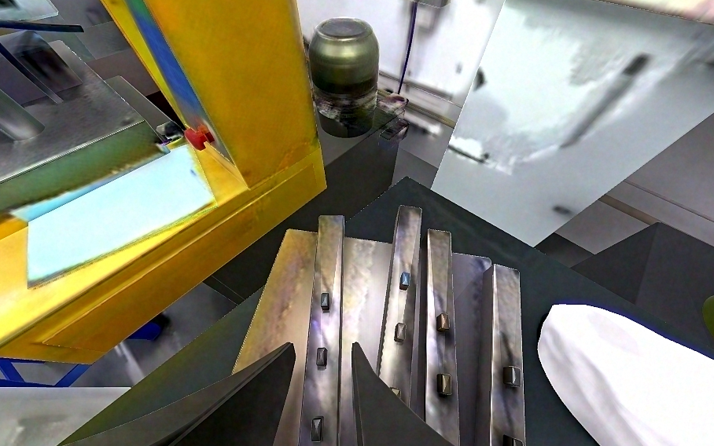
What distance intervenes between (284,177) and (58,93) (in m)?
0.43

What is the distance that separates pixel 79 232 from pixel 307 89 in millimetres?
400

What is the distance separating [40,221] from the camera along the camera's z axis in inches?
14.24

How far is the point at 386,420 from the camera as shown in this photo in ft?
0.15

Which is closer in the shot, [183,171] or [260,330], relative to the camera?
[260,330]

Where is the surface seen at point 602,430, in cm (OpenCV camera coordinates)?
(19.7, 16.9, 18.1)

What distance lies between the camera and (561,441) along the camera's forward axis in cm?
19.1

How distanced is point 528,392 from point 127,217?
0.56 metres

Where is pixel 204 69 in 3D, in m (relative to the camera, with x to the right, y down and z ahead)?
(-0.165, -0.164, 0.266)

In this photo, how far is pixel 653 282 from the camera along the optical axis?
62.2cm

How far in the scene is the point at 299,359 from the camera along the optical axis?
13.2cm

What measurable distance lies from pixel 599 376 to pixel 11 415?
3.309 feet

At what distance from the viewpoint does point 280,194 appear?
469mm

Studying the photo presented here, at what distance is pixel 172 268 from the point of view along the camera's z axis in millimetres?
376

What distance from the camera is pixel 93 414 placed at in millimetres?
634

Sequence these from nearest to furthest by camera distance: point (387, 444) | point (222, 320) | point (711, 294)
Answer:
point (387, 444)
point (222, 320)
point (711, 294)

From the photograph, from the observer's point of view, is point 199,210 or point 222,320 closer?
point 222,320
